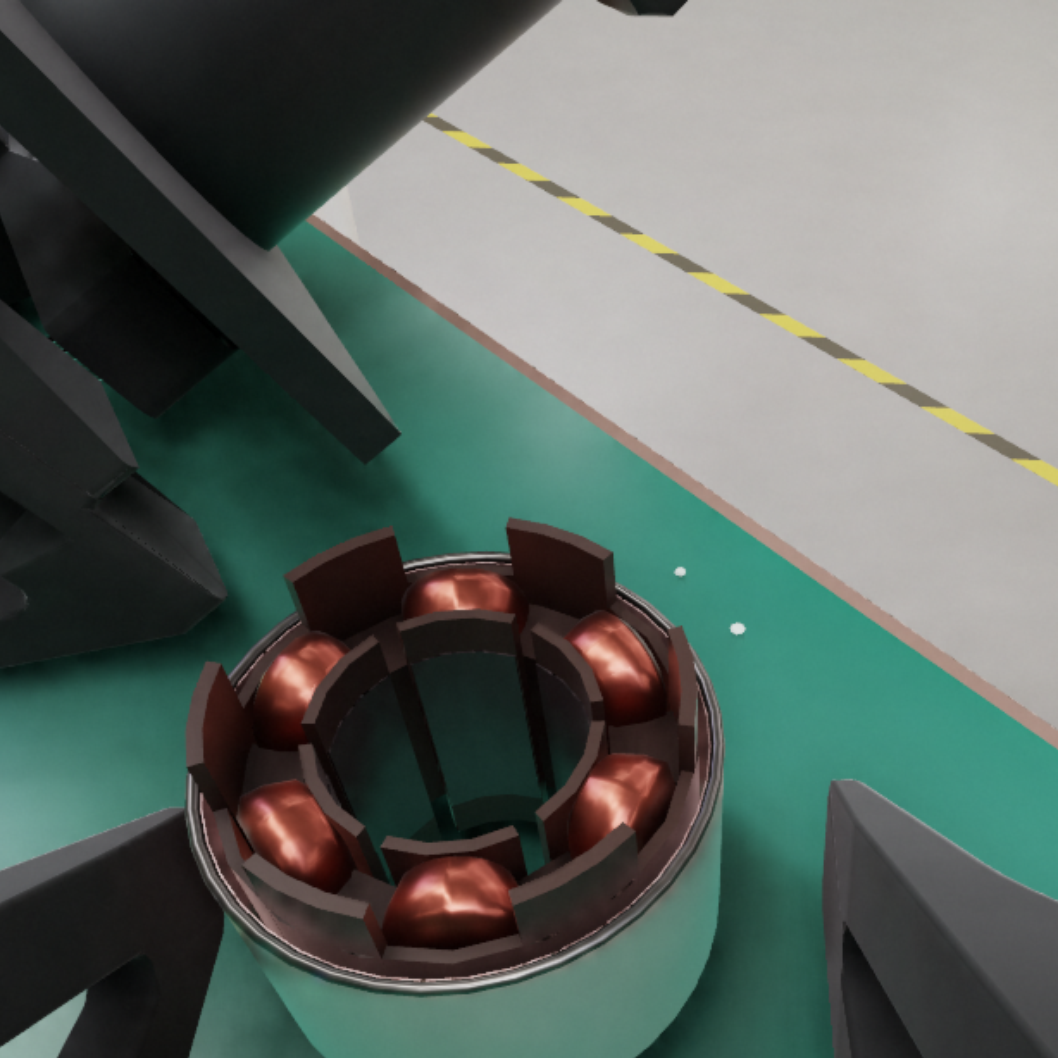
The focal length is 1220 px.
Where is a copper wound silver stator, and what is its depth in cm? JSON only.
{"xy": [483, 636], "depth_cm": 11.0}
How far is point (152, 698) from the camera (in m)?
0.15
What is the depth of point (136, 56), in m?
0.13
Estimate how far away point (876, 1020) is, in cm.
10.0
